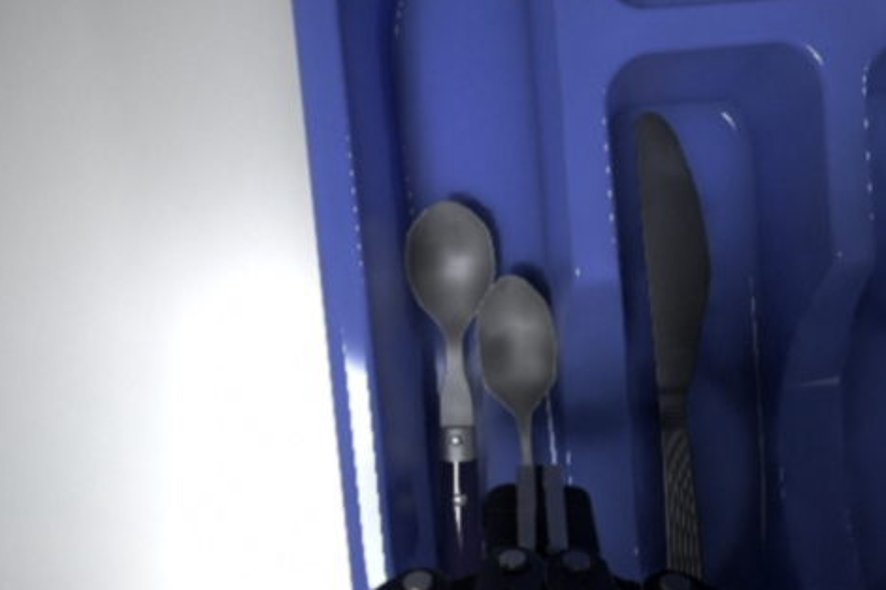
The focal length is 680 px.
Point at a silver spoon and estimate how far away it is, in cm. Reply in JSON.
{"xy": [502, 351], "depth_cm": 21.9}
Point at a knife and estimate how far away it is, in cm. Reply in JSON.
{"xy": [689, 270], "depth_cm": 21.7}
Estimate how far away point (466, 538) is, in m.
0.215
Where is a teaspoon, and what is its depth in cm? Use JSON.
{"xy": [434, 244], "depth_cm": 21.5}
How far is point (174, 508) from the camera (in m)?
0.227
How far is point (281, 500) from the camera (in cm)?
22.7
